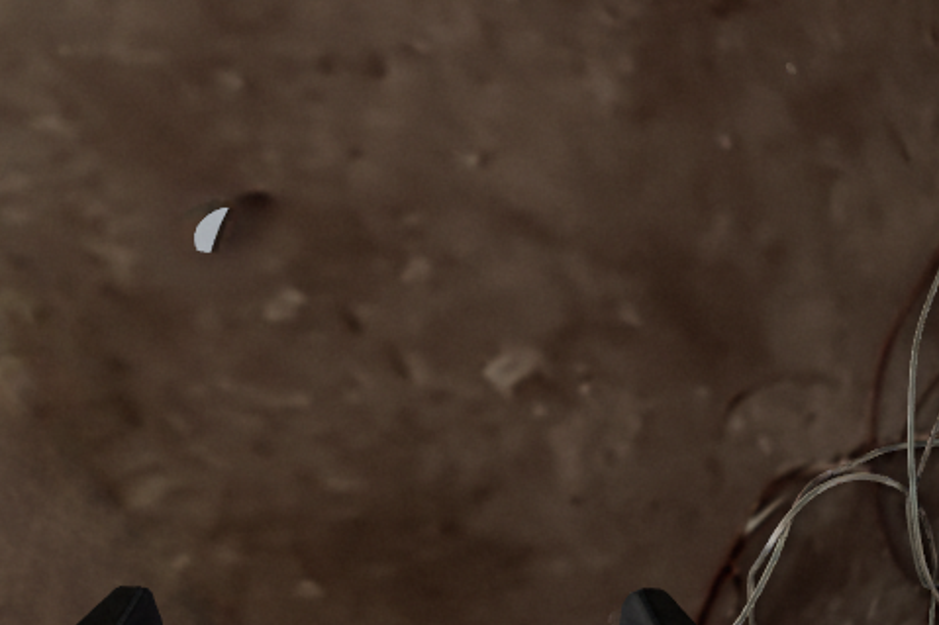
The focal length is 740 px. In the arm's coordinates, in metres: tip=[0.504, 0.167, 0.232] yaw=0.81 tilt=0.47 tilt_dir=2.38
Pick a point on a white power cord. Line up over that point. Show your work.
White power cord: at (912, 506)
Where the gripper would land: (393, 372)
Offset right in the picture: about 0.316 m
Offset up in the picture: about -0.080 m
Picture right, in the arm's axes = (cos(yaw), sin(yaw)) = (cos(0.81), sin(0.81)) = (0.689, 0.724)
Picture up, in the arm's axes = (-sin(yaw), cos(yaw)) = (-0.724, 0.689)
Move = offset right * picture right + offset up * picture up = 0.316 * (0.689, 0.724) + (-0.080) * (-0.724, 0.689) = (0.276, 0.174) m
New position = tip + move = (0.504, 0.167) + (0.276, 0.174) = (0.780, 0.341) m
Length of the move = sqrt(0.276^2 + 0.174^2) = 0.326 m
Lined up already (within 0.02 m)? 0.326 >= 0.02, so no
